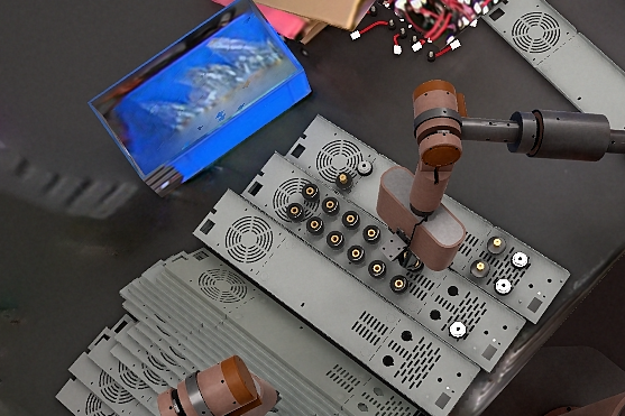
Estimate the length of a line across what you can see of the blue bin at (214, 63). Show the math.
Real span ≈ 36.1 cm
Edges: (122, 151), (281, 39)
Apparent span = sqrt((281 - 122)^2 + (151 - 39)^2) = 194 px
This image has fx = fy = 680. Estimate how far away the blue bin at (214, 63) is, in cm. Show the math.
Depth = focal length * real span / apparent span = 680 * 36.1 / 194 = 126.5 cm
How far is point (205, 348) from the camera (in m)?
1.144
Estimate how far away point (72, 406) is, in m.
1.201
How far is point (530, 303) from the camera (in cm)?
112.7
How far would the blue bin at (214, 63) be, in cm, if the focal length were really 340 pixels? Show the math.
Depth = focal length * real span / apparent span = 340 * 36.1 / 194 = 63.3 cm
